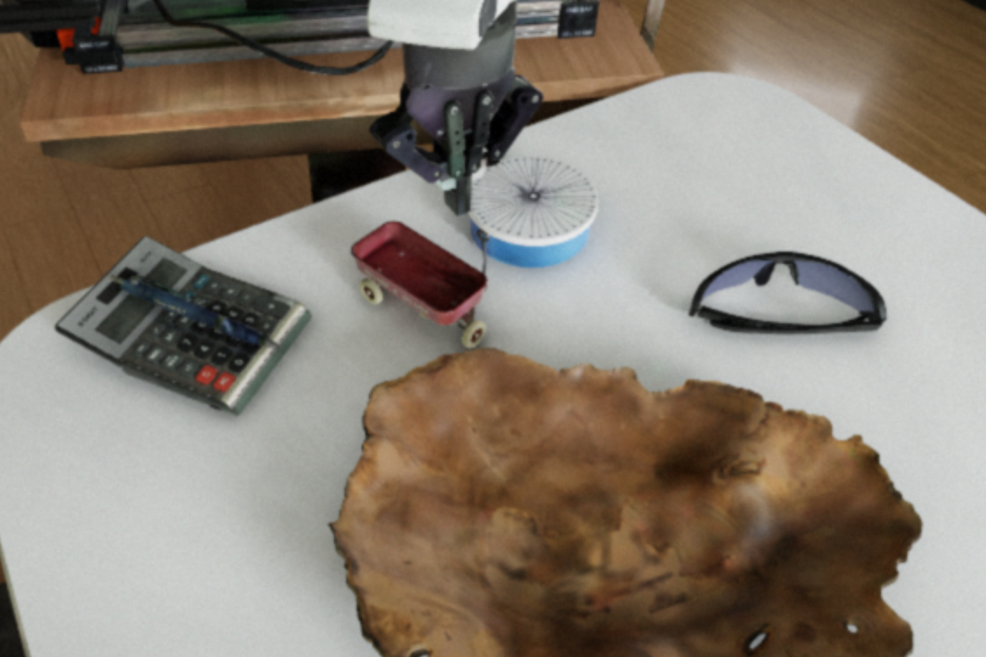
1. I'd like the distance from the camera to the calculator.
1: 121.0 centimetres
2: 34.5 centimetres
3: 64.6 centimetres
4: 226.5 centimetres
3
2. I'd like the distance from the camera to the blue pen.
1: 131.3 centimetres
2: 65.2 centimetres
2
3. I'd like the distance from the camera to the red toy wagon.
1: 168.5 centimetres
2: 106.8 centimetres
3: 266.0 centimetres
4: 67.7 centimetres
4
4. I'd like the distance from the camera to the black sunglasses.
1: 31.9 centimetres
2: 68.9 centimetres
2
